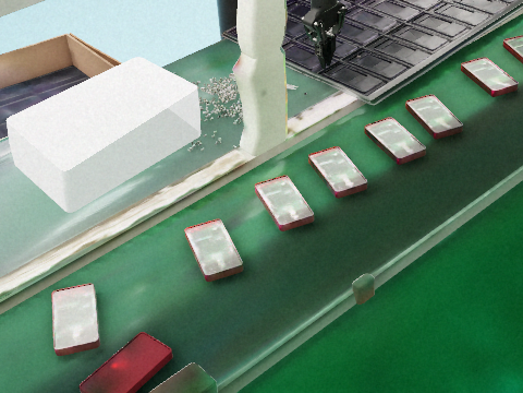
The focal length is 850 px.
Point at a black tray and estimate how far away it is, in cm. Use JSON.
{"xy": [515, 6], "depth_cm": 187.4}
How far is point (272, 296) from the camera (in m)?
1.24
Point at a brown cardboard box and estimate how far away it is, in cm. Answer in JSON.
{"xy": [22, 69], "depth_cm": 213.0}
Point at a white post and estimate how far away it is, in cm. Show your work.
Location: (264, 128)
Edge pixels: (235, 78), (286, 78)
Span in the image = 286 - 235 = 51 px
True span ≈ 8.6 cm
Depth = focal length * true span / span in the image = 850 * 8.6 / 51 = 143.3 cm
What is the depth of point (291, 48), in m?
1.77
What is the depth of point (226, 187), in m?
1.44
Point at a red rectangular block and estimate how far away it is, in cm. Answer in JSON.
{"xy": [142, 360], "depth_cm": 113.6}
